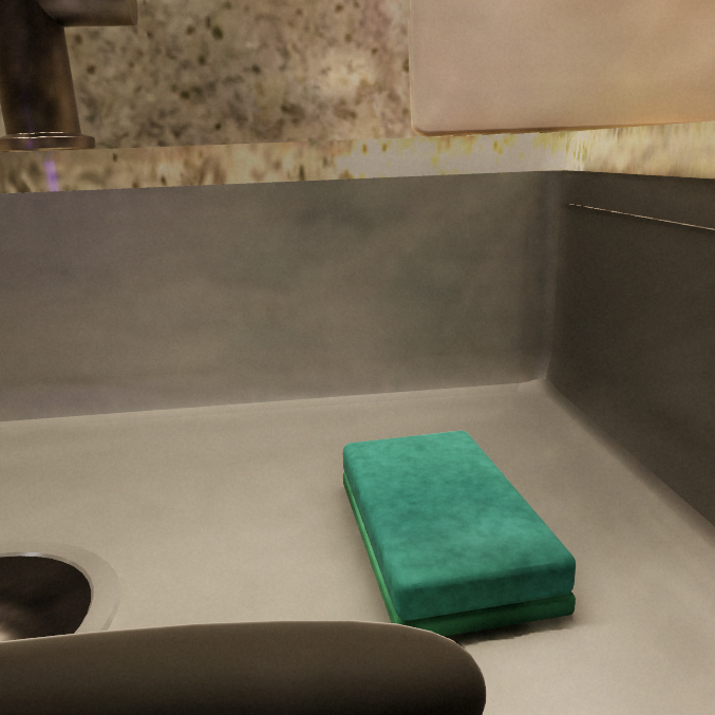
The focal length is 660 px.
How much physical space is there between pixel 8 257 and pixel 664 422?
33.5 centimetres

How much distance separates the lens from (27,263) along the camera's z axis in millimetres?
355

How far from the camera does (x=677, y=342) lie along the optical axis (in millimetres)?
273

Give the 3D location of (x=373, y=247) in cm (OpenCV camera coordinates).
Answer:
(0.9, -6.1, 37.2)

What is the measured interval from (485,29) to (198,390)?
25.7 centimetres

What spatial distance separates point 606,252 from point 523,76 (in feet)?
0.385

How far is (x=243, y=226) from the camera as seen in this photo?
14.22 inches

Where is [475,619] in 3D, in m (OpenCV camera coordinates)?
(0.036, 0.080, 0.201)

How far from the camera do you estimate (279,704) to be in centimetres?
8.5

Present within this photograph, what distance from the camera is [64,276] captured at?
359 mm

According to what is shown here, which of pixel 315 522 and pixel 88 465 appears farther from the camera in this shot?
pixel 88 465

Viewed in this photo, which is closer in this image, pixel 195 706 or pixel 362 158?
pixel 195 706

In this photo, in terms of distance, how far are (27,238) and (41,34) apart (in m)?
0.102

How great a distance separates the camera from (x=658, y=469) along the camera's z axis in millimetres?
279

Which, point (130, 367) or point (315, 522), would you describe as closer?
point (315, 522)

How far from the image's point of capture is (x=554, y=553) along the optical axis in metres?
0.204

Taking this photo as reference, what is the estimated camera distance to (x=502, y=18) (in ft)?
1.202

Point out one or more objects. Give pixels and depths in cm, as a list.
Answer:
- green sponge (471, 519): 22.5 cm
